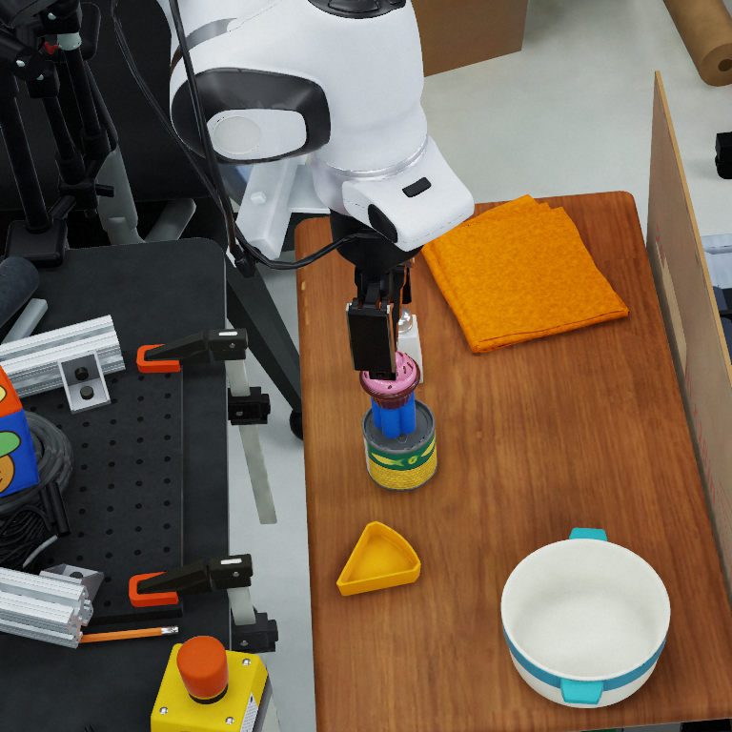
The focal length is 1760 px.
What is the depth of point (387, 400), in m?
1.48
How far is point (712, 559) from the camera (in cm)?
148.3
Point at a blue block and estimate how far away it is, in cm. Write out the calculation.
Position in the image: (392, 422)
Endpoints: (372, 418), (415, 413)
Size in pixels = sqrt((415 - 372)**2 + (418 - 413)**2) = 43 px
Actual size ~ 3.9 cm
Distance = focal length * actual size / size in pixels = 1760 * 3.9 / 43 = 159.6 cm
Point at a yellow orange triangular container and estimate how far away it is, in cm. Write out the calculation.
Position in the image: (383, 560)
Endpoints: (351, 553), (407, 583)
Size in pixels = sqrt((407 - 351)**2 + (583 - 553)**2) = 64 px
Actual size ~ 5.3 cm
Distance = focal length * actual size / size in pixels = 1760 * 5.3 / 64 = 145.8 cm
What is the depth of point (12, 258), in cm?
174.7
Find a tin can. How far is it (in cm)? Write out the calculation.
Position in the image: (418, 468)
Endpoints: (367, 469), (437, 459)
Size in pixels = sqrt((437 - 367)**2 + (469 - 459)**2) = 71 px
Actual size ~ 6.3 cm
Distance = focal length * actual size / size in pixels = 1760 * 6.3 / 71 = 156.2 cm
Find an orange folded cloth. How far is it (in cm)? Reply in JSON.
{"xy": [532, 258], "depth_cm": 171.8}
